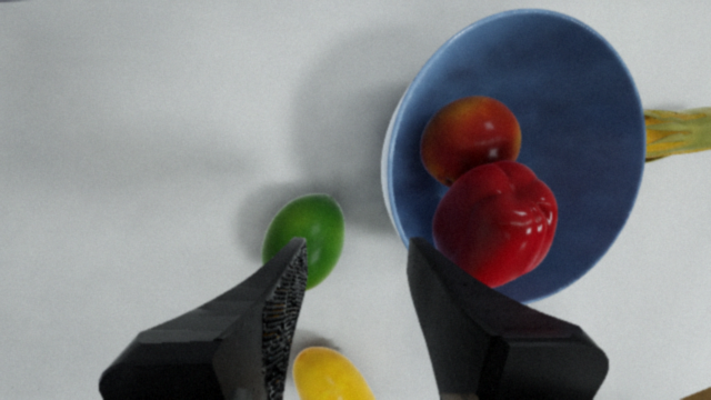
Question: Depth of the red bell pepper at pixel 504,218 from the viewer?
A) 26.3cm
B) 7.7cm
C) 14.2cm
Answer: C

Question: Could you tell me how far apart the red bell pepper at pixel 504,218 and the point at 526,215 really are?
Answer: 1.1cm.

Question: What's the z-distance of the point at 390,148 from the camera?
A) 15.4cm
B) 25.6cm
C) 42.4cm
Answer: A

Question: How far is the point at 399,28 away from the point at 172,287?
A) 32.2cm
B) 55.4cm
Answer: A

